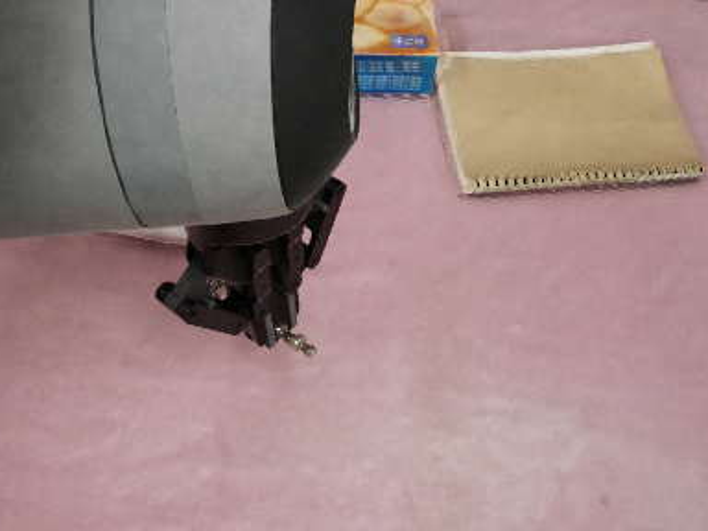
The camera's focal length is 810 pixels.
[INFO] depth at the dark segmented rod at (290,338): 50.9cm
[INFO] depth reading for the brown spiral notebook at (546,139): 69.3cm
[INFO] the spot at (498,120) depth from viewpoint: 70.0cm
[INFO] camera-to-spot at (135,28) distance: 20.8cm
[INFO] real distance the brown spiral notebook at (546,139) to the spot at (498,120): 4.4cm
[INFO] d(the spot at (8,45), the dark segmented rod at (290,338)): 32.2cm
